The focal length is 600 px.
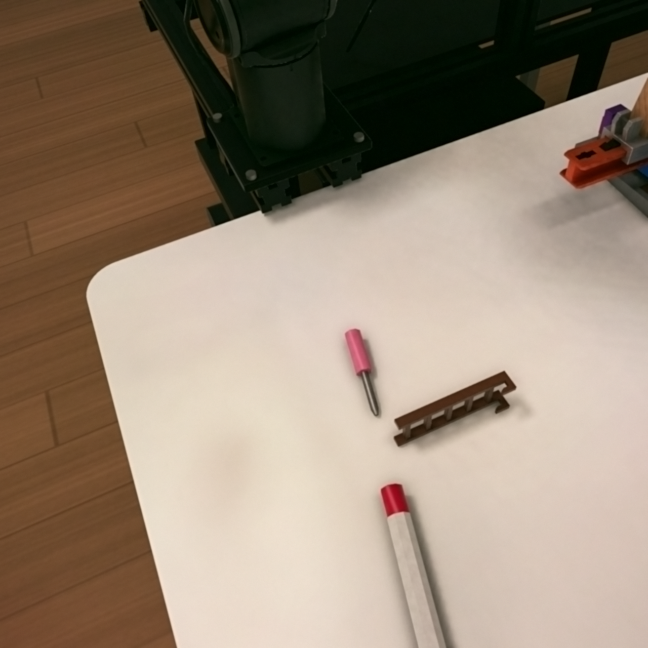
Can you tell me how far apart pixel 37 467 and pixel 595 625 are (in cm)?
118.7

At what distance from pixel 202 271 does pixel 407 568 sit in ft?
0.983

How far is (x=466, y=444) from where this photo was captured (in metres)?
0.410

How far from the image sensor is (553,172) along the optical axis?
0.561m

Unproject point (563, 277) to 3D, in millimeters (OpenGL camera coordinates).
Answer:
(194, 38, -488)

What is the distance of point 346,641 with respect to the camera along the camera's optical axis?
1.136 ft

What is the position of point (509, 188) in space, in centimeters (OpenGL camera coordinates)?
(17.0, 12.5, -55.3)

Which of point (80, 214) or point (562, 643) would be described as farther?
point (80, 214)

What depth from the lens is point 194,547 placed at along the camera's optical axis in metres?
0.384

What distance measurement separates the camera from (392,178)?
1.882 ft

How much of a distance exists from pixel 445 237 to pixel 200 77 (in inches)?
12.76

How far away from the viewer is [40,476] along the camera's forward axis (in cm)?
123.9

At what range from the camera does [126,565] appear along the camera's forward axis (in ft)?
3.671

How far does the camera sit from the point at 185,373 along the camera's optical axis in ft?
1.518

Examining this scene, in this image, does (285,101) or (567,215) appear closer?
(285,101)

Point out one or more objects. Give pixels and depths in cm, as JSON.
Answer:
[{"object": "bearer", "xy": [602, 153], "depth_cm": 46.6}, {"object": "ladder", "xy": [486, 385], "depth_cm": 40.2}, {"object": "post", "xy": [426, 623], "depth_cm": 33.1}]

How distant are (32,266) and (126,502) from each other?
75.2cm

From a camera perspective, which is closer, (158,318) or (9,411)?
(158,318)
